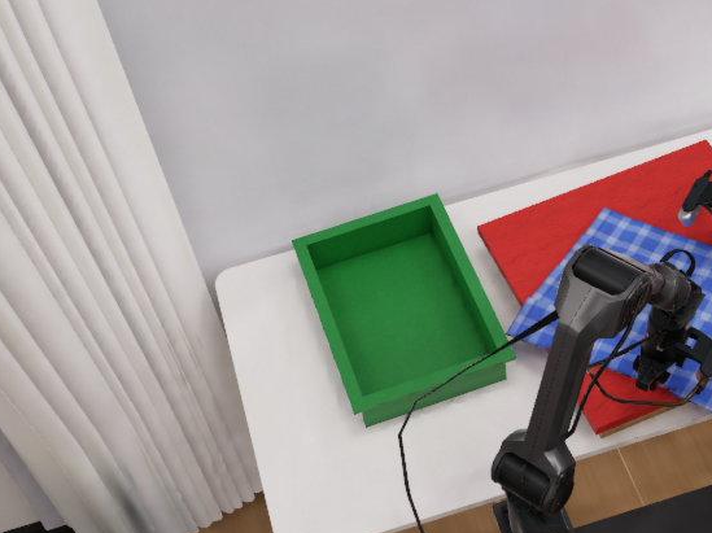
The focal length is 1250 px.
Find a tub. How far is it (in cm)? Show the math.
Location: (383, 327)
Opposite edges: (325, 335), (478, 280)
Size in the image = sqrt((478 - 325)^2 + (335 - 280)^2) = 163 px
Physical size: about 27.4 cm
Distance from the camera = focal length * physical size / size in the image = 1250 * 27.4 / 163 = 210.1 cm
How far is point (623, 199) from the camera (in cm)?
218.9
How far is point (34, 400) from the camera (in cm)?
215.9
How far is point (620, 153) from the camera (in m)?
2.382
